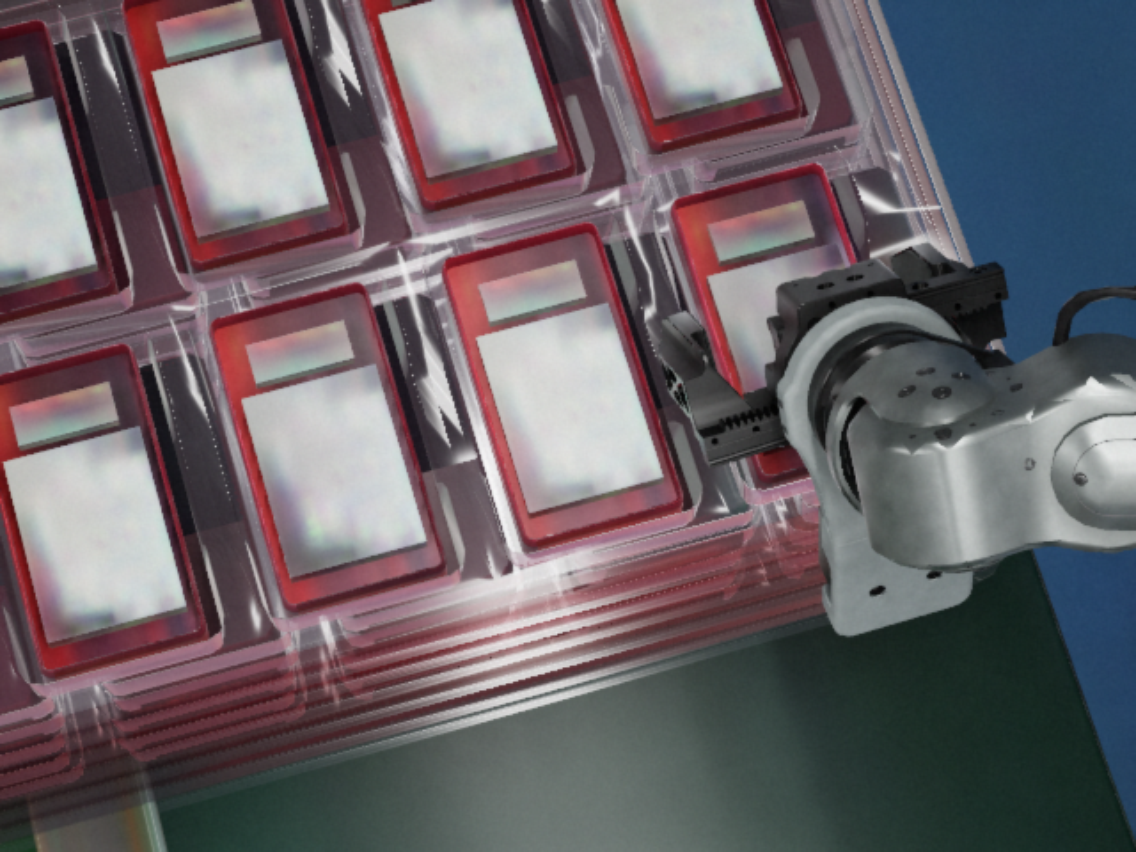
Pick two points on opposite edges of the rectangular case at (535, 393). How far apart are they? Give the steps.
Physical size: about 6.0 cm
Edge pixels: (479, 410), (640, 362)
Size in the image = sqrt((640 - 479)^2 + (410 - 362)^2) = 168 px
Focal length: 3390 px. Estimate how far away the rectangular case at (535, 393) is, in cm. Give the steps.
Depth = focal length * physical size / size in the image = 3390 * 6.0 / 168 = 121.1 cm
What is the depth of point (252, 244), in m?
1.225
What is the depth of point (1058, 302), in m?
2.167
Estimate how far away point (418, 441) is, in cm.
121.0
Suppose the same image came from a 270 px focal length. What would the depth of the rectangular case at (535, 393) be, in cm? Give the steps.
Depth = focal length * physical size / size in the image = 270 * 6.0 / 168 = 9.6 cm
